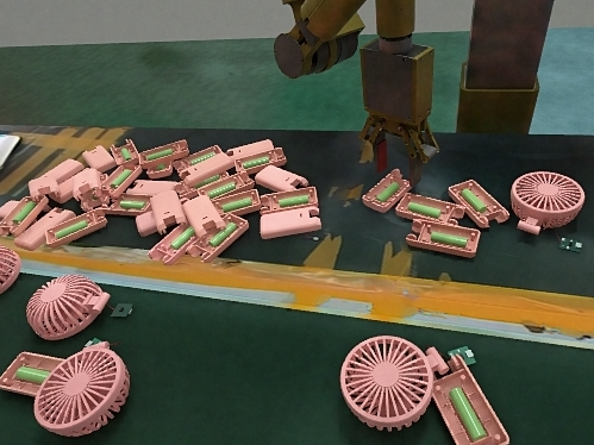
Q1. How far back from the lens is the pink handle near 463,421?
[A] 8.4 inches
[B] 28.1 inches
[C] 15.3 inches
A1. C

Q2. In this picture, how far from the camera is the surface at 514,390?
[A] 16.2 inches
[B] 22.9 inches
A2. A

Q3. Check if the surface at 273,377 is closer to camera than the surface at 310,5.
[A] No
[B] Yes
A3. B

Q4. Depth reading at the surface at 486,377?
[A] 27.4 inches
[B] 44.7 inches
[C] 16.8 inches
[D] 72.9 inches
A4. C

